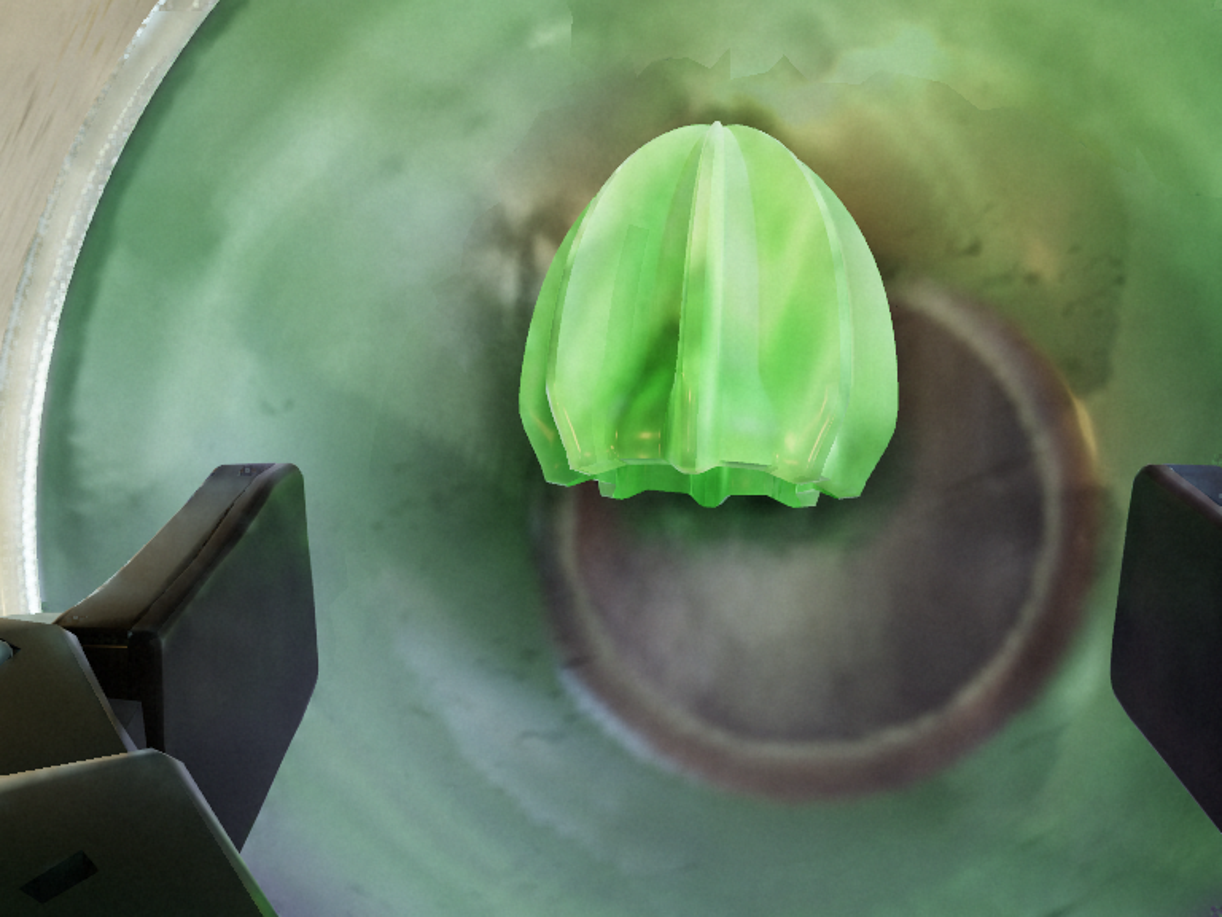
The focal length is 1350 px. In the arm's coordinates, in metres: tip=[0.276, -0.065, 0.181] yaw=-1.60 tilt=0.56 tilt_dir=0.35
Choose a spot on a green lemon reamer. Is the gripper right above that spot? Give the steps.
Green lemon reamer: at (724, 346)
Where the gripper would land: (805, 630)
Gap right in the image: about -0.007 m
Gap up in the image: about 0.037 m
Image right, in the arm's axes = (cos(yaw), sin(yaw)) = (cos(-1.60), sin(-1.60)) = (-0.029, -1.000)
Image up, in the arm's axes = (-sin(yaw), cos(yaw)) = (1.000, -0.029)
Move = gap right * image right + gap up * image up = -0.007 * (-0.029, -1.000) + 0.037 * (1.000, -0.029) = (0.037, 0.006) m
New position = tip + move = (0.276, -0.065) + (0.037, 0.006) = (0.313, -0.059) m
Length of the move = sqrt(0.037^2 + 0.006^2) = 0.037 m
Lined up (within 0.02 m)? 0.037 >= 0.02, so no
